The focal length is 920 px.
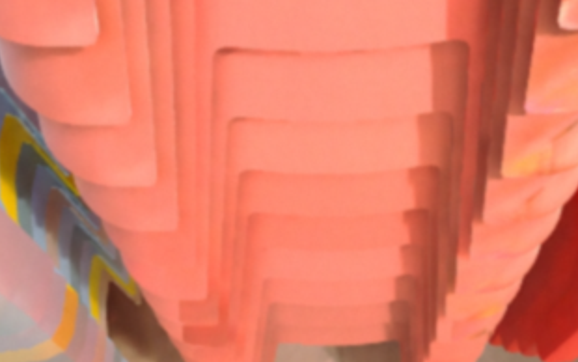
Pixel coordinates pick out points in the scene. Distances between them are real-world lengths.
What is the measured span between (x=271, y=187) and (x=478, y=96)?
17.3 cm

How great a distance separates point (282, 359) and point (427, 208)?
66.3 centimetres

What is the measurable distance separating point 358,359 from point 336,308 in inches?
16.34

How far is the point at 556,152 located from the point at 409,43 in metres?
0.107

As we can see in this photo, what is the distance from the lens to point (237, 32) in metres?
0.445

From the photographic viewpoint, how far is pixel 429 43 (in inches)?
18.39

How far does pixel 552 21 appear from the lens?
0.391m

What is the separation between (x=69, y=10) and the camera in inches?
14.42

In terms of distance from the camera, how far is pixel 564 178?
21.79 inches

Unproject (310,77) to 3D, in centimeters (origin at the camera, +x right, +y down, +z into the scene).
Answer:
(1.1, -5.4, 48.3)

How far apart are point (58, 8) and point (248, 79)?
0.144m

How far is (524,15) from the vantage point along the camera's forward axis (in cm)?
39.9

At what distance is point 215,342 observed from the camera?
83.4 centimetres

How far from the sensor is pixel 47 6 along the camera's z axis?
365 mm

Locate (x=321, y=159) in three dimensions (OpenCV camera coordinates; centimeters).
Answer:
(2.0, -1.3, 56.7)

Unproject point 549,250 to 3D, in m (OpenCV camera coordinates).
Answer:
(0.224, 0.060, 0.805)

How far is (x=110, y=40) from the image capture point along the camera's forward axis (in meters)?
0.395
